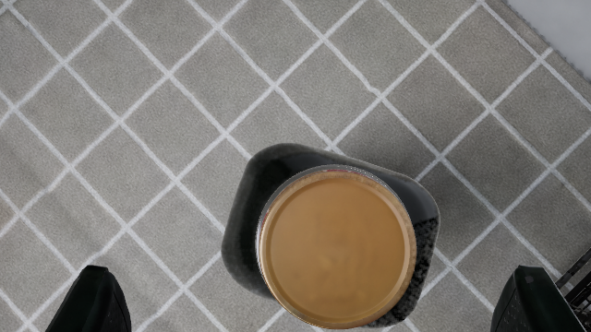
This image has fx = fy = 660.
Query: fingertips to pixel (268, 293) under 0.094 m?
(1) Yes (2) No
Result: 1
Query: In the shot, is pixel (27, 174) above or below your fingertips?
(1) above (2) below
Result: 1
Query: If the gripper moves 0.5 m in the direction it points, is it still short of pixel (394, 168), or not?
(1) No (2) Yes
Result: 1
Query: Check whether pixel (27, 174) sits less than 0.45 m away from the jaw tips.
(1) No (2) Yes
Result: 2
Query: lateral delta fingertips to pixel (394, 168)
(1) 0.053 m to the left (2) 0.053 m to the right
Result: 2
